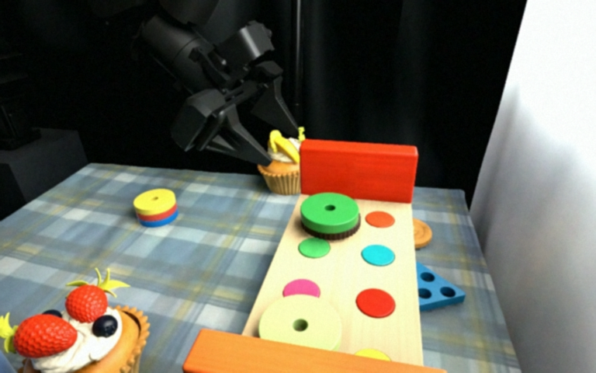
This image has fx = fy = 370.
dist the strawberry cupcake at [60, 348] to the spot at [121, 228] (mm) = 214
dist the dark round disc at [318, 235] to the blue triangle at [441, 284] (mm) = 118
camera depth of the stacked rings at [150, 207] (mm) = 393
farther one between the strawberry cupcake at [60, 348] and the blue triangle at [441, 284] = blue triangle
